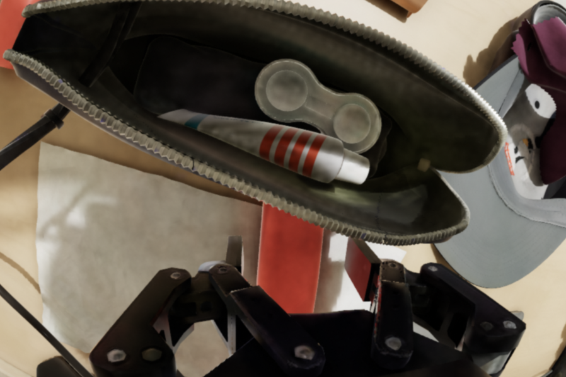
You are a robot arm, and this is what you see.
Prompt: How far do I shift left or right to line up with pixel x=158, y=207? I need it in cm.
Response: left: 8.5 centimeters

Prompt: do i go right to grab pixel x=374, y=12? Answer yes or no.
Response: yes

Prompt: How far does the arm still need to advance before the fingertips are even with pixel x=158, y=207? I need it in cm.
Response: 2.6 centimeters

Prompt: Along the direction of approach, how far does pixel x=374, y=12 lie ahead of the tips? I need it in cm.
Response: 3.1 centimeters

